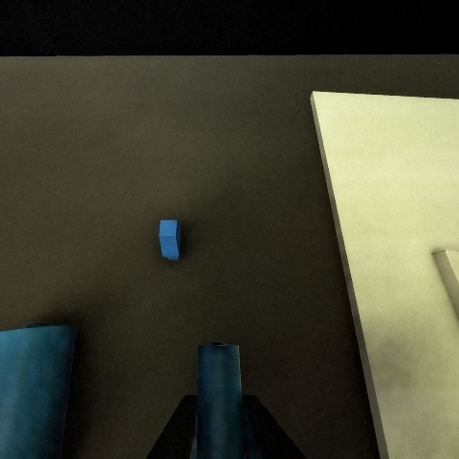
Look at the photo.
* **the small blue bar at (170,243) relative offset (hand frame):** 0.022 m to the left, 0.046 m up and 0.054 m forward
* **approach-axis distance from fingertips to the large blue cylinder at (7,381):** 0.013 m
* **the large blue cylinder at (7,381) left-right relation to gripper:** Left
